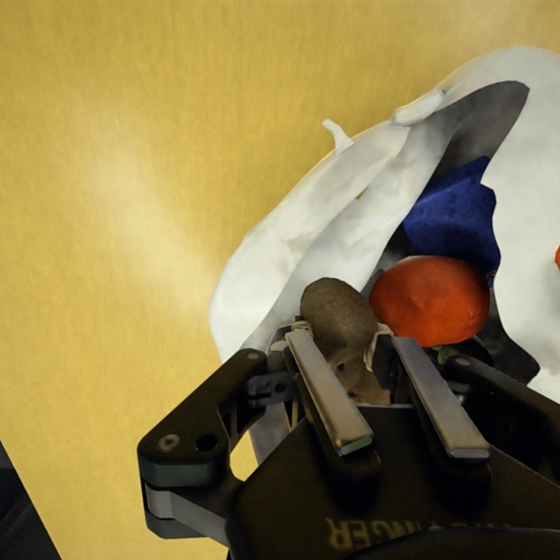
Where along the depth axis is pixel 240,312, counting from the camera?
Approx. 17.5 centimetres.

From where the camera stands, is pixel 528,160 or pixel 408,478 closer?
Pixel 408,478.

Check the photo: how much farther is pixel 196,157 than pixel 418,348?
Approx. 15.5 centimetres.

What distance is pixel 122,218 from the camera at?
Approx. 29.5 centimetres.

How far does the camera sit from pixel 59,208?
Approx. 29.7 centimetres.

